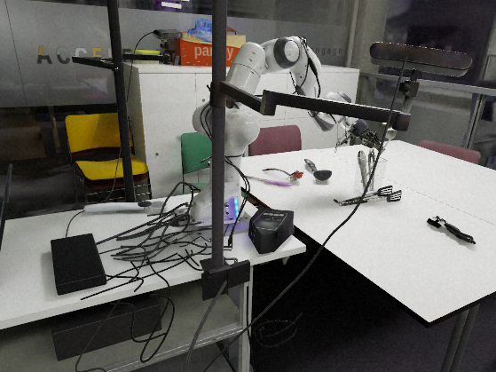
<question>Let me know the depth of the black ladle. Roughly is fine.</question>
<answer>1.9 meters.</answer>
<question>Find the distance between the black ladle at (317, 173) and the black case at (276, 228). Roughly is fine.</question>
<answer>0.7 meters.</answer>
<question>please estimate depth for the black box at (82, 258)
Roughly is fine.</question>
<answer>1.1 meters.</answer>
<question>Check whether the width of the black case at (276, 228) is under 0.07 meters.</question>
<answer>No.</answer>
